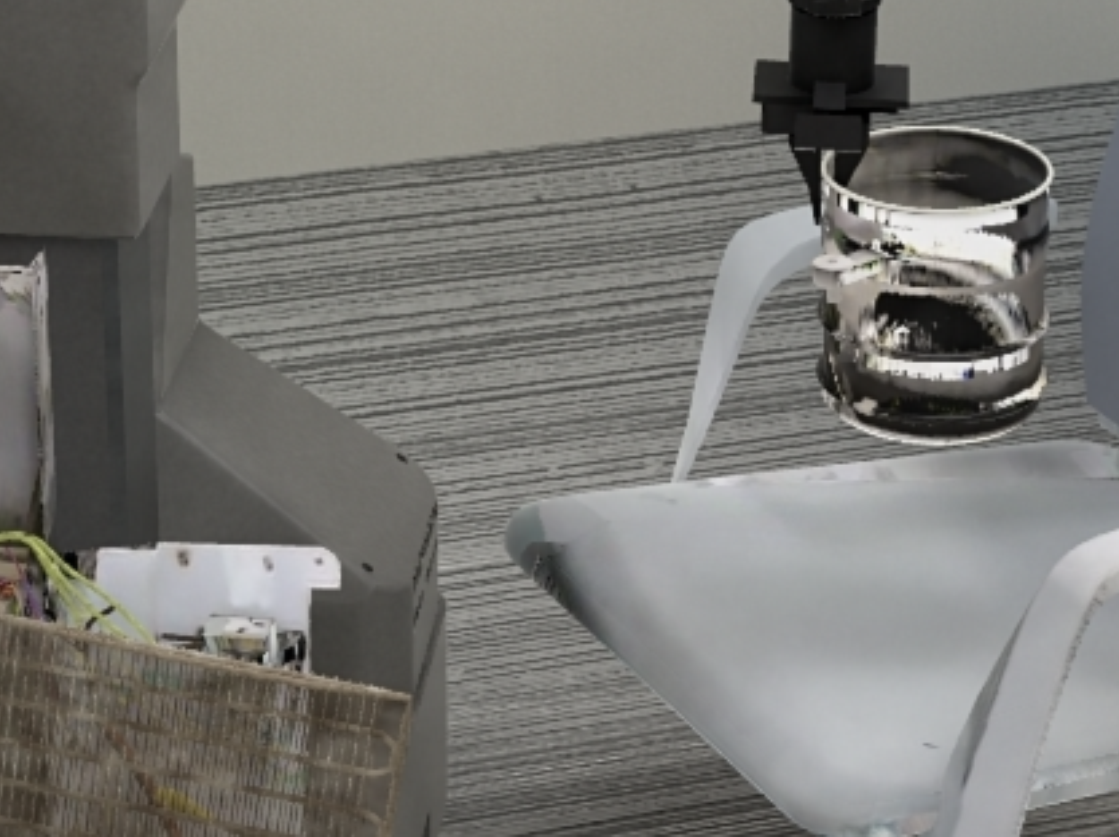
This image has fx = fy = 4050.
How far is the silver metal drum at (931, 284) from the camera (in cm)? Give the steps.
Physical size ~ 22.4 cm
Endpoints: (928, 444), (934, 126)
Size in the image = sqrt((934 - 928)**2 + (444 - 126)**2) = 318 px
Depth = focal length * physical size / size in the image = 4050 * 22.4 / 318 = 285.3 cm
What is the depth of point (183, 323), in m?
3.214
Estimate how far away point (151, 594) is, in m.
2.472
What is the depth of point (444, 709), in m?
3.329
